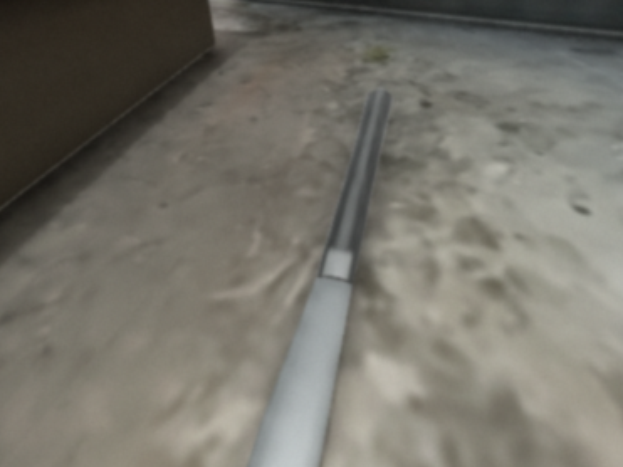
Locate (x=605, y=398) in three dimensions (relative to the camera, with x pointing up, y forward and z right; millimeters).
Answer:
(-36, 81, 68)

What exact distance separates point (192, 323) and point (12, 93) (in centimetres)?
10.5

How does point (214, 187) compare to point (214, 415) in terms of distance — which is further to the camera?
point (214, 187)

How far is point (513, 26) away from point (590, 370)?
0.974ft

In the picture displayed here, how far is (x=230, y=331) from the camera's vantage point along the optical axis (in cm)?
9.8

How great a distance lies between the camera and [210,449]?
82 mm

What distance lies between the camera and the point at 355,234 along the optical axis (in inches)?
4.16

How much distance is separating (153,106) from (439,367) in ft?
0.593

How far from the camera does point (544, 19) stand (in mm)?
238

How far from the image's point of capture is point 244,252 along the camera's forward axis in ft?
0.373

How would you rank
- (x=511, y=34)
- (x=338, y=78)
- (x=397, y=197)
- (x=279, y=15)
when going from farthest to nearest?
1. (x=279, y=15)
2. (x=511, y=34)
3. (x=338, y=78)
4. (x=397, y=197)

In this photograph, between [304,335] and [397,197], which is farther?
[397,197]

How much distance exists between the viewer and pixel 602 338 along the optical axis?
8.9cm

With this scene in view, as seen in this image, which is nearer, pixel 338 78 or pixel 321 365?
pixel 321 365

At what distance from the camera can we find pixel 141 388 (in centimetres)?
9.1

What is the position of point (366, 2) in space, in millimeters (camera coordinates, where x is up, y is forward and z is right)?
(224, 282, 55)

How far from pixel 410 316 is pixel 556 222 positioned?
0.221 ft

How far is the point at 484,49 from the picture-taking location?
8.69 inches

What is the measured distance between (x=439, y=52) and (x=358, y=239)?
193 millimetres

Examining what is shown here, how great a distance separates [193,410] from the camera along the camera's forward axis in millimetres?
87

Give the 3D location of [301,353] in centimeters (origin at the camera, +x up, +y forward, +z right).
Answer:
(-2.6, 8.7, -0.1)

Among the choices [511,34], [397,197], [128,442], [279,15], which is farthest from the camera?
[279,15]

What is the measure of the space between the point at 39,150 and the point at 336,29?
22.9cm
